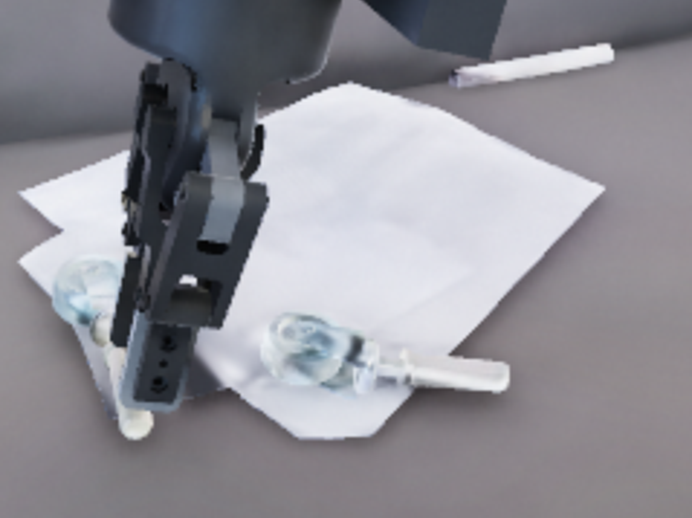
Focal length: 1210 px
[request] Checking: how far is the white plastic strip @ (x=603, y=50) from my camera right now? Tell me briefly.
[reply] About 966 millimeters from the camera.
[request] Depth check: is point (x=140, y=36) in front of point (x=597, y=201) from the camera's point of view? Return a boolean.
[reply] true
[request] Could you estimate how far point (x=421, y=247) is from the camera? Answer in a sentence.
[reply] It's about 680 millimeters away.
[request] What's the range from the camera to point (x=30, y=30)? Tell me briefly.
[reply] 732 millimeters.
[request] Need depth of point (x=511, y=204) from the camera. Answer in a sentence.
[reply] I'd say 727 millimeters.
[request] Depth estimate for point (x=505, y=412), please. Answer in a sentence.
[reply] Its depth is about 594 millimeters.
